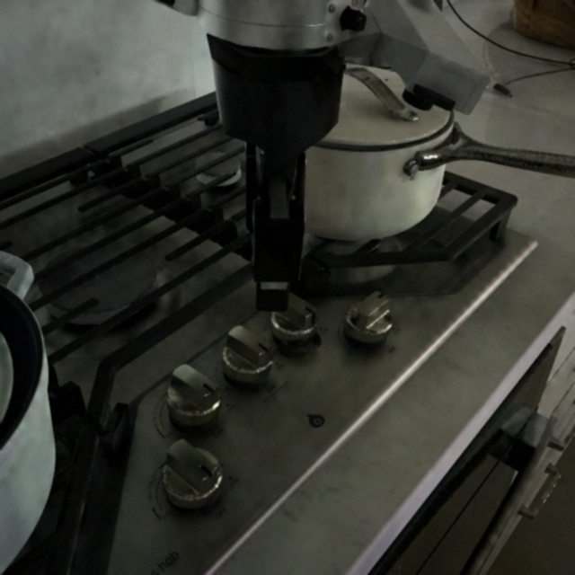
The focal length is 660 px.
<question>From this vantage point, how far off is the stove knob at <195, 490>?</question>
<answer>About 456 mm</answer>
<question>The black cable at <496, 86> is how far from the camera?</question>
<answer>About 1119 mm</answer>
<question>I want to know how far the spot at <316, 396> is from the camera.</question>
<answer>About 557 mm</answer>
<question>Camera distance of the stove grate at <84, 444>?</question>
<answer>About 470 mm</answer>
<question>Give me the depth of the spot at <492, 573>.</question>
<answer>About 1434 mm</answer>
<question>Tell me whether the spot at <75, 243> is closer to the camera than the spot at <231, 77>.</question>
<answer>No</answer>
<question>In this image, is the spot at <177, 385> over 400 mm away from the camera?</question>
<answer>Yes</answer>
